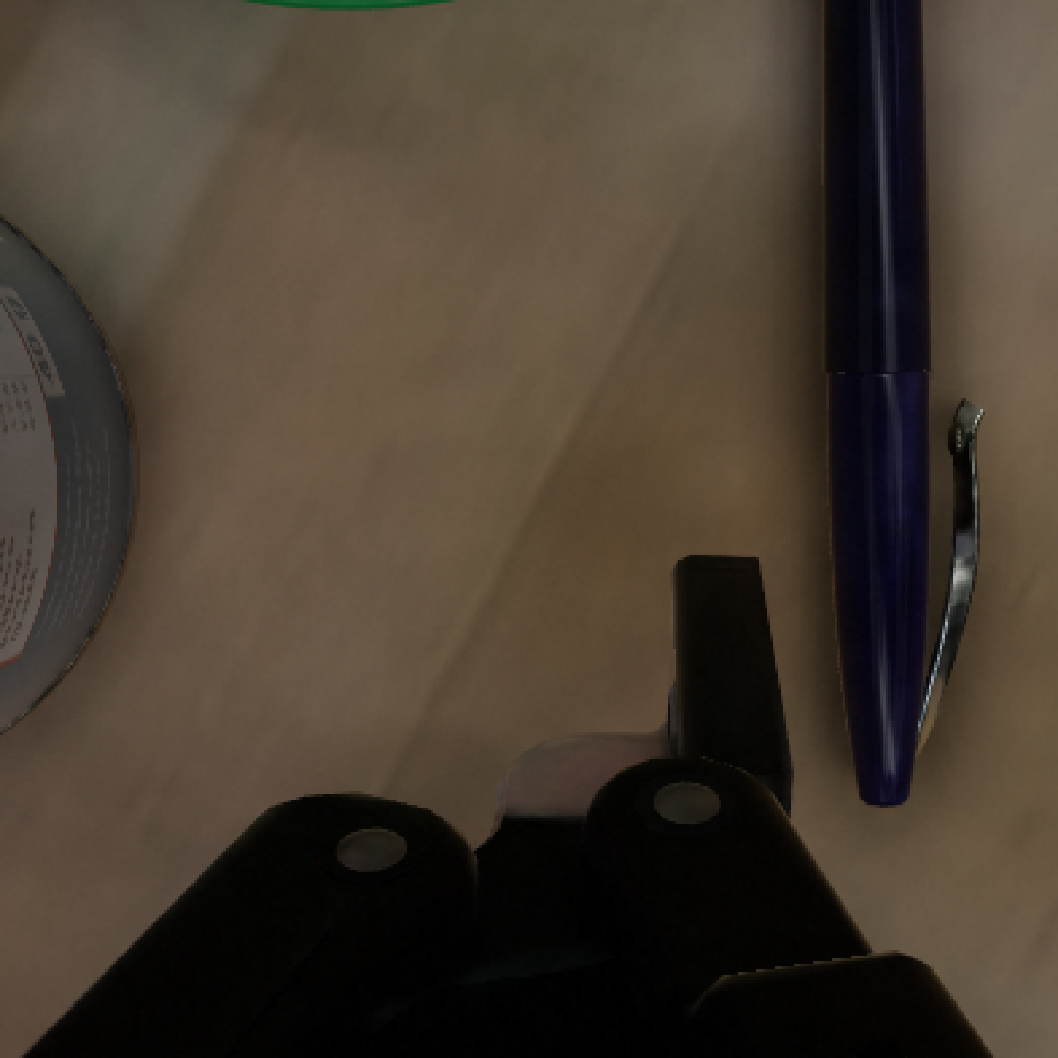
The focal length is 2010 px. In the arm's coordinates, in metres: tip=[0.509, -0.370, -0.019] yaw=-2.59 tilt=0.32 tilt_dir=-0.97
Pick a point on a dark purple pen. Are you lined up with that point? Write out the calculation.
Dark purple pen: at (887, 9)
Where the gripper would land: (890, 574)
Error right in the picture: about -0.003 m
Error up in the picture: about 0.064 m
Picture right, in the arm's axes = (cos(yaw), sin(yaw)) = (cos(-2.59), sin(-2.59)) = (-0.852, -0.524)
Picture up, in the arm's axes = (-sin(yaw), cos(yaw)) = (0.524, -0.852)
Move = error right * picture right + error up * picture up = -0.003 * (-0.852, -0.524) + 0.064 * (0.524, -0.852) = (0.036, -0.053) m
Goal = tip + move = (0.509, -0.370) + (0.036, -0.053) = (0.545, -0.423) m
Distance to move = sqrt(0.036^2 + (-0.053)^2) = 0.064 m
Lined up (within 0.02 m)? 0.064 >= 0.02, so no
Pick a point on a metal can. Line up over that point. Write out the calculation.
Metal can: at (30, 539)
Where the gripper would land: (890, 574)
Error right in the picture: about -0.089 m
Error up in the picture: about 0.002 m
Picture right, in the arm's axes = (cos(yaw), sin(yaw)) = (cos(-2.59), sin(-2.59)) = (-0.852, -0.524)
Picture up, in the arm's axes = (-sin(yaw), cos(yaw)) = (0.524, -0.852)
Move = error right * picture right + error up * picture up = -0.089 * (-0.852, -0.524) + 0.002 * (0.524, -0.852) = (0.077, 0.045) m
Goal = tip + move = (0.509, -0.370) + (0.077, 0.045) = (0.586, -0.325) m
Distance to move = sqrt(0.077^2 + 0.045^2) = 0.089 m
Lined up before the move (within 0.02 m)? 0.089 >= 0.02, so no
